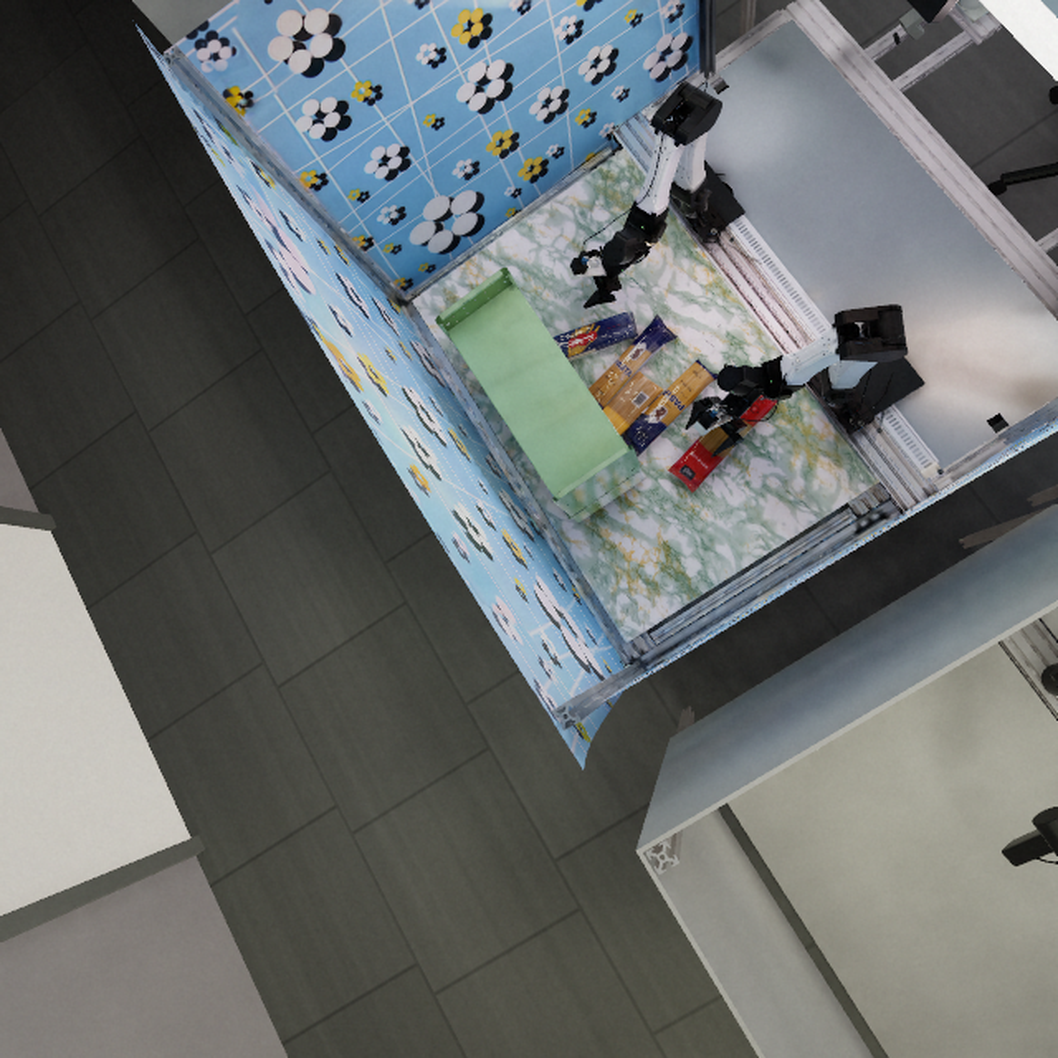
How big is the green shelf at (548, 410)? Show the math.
Physical size ≈ 58.2 cm
Edges: (467, 294), (611, 500)
Size in pixels = √((611 − 467)² + (500 − 294)²) = 251 px
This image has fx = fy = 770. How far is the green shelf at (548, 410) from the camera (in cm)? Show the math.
Depth = focal length × physical size / size in pixels = 770 × 58.2 / 251 = 178.5 cm
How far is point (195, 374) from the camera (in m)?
3.16
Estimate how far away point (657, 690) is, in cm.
260.1
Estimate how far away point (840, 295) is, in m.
1.88
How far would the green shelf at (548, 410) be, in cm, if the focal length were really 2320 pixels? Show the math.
Depth = focal length × physical size / size in pixels = 2320 × 58.2 / 251 = 537.9 cm
